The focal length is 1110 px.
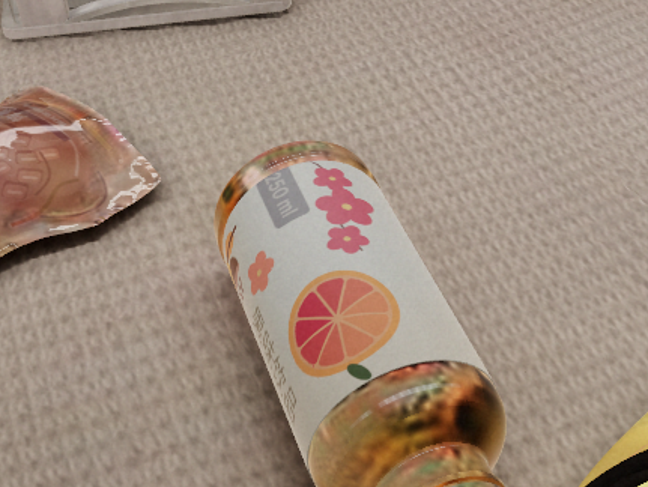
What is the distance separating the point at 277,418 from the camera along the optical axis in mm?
408

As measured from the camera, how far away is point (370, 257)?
1.223 feet

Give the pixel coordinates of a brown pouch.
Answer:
[54,163]

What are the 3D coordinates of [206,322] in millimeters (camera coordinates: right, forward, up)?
(-47, 445, -32)

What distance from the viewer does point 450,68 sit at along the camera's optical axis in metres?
0.571

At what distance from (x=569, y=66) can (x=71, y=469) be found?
1.063ft

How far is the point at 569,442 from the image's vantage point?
393 mm

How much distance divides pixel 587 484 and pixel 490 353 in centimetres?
8.7

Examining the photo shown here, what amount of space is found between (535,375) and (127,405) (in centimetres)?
15.5

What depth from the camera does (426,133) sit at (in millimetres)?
531

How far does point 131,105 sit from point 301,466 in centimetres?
24.1

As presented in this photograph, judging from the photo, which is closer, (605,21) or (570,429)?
(570,429)

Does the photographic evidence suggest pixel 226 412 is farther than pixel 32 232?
No

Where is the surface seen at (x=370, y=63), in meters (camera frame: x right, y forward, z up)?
(0.024, 0.578, 0.094)

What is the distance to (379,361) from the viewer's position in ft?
1.108

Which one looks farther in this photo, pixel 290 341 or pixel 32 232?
pixel 32 232

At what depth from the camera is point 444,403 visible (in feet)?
1.083

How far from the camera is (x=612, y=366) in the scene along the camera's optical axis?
1.371 feet
